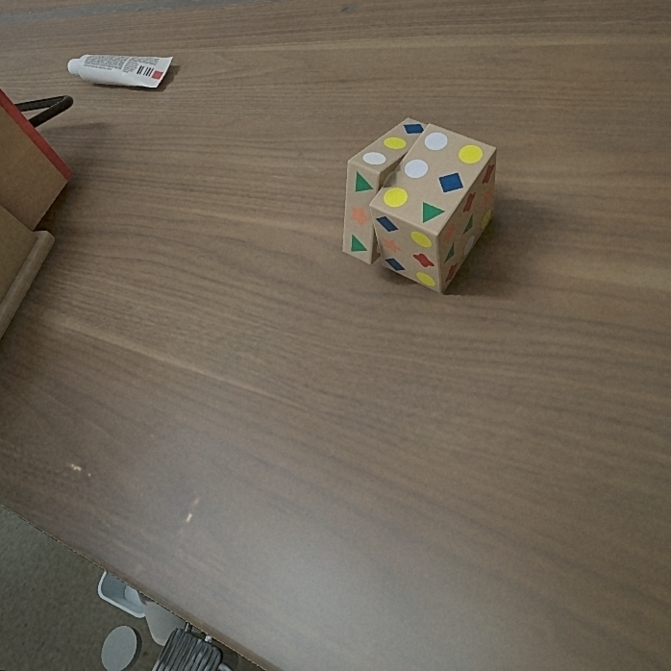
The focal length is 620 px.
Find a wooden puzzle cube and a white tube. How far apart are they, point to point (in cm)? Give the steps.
Wooden puzzle cube: at (444, 184), depth ≈ 28.8 cm
White tube: at (116, 67), depth ≈ 56.4 cm
Difference in the image plane ≈ 30.1 cm
Depth difference = 56.4 - 28.8 = 27.6 cm
Distance = sqrt(difference in the image plane^2 + depth difference^2) = sqrt(30.1^2 + 27.6^2) = 40.8 cm
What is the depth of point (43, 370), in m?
0.40
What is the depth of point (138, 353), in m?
0.38
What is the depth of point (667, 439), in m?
0.25
